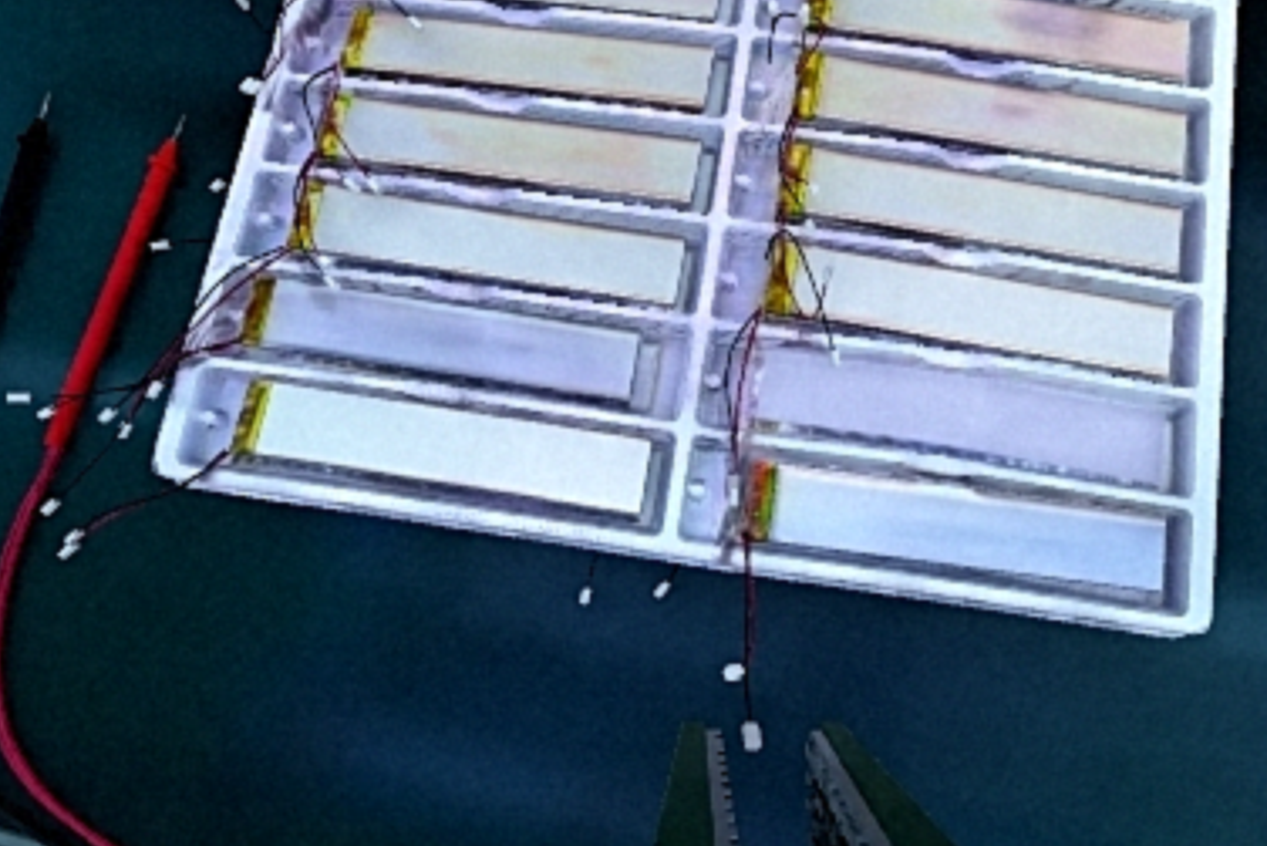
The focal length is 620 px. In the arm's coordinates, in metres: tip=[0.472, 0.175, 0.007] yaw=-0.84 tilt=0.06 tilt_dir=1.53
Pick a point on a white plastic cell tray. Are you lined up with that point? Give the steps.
White plastic cell tray: pixel (689, 517)
Spot straight below the gripper: (744, 690)
Gap right in the picture ≈ -0.017 m
Gap up in the picture ≈ 0.054 m
Picture right, in the arm's axes = (cos(yaw), sin(yaw)) = (cos(-0.84), sin(-0.84)) = (0.667, -0.745)
Picture up, in the arm's axes = (-sin(yaw), cos(yaw)) = (0.745, 0.667)
Move = gap right × picture right + gap up × picture up = -0.017 × (0.667, -0.745) + 0.054 × (0.745, 0.667) = (0.029, 0.049) m
Target = tip + move = (0.472, 0.175) + (0.029, 0.049) = (0.501, 0.224) m
Distance to move = √(0.029² + 0.049²) = 0.057 m
Lined up (within 0.02 m)? 0.057 ≥ 0.02, so no
